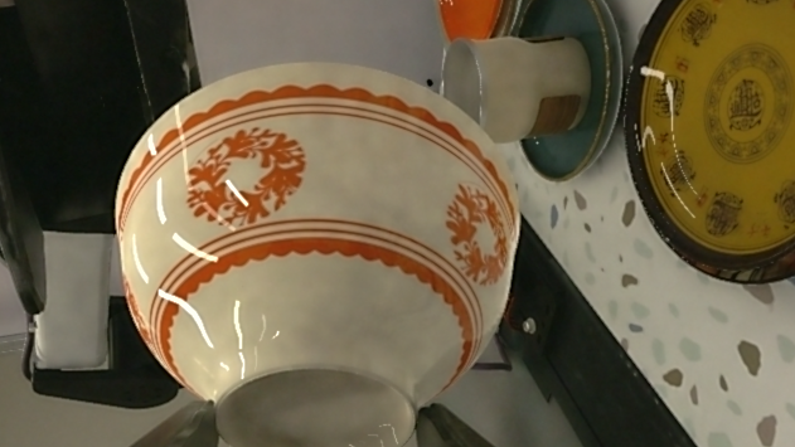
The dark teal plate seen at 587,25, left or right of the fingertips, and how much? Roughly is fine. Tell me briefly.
17cm right, approximately.
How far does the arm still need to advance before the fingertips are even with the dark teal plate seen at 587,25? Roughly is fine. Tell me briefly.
Close to 34cm.
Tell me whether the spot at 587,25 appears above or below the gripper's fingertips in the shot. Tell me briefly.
The spot at 587,25 appears above the gripper's fingertips in the shot.
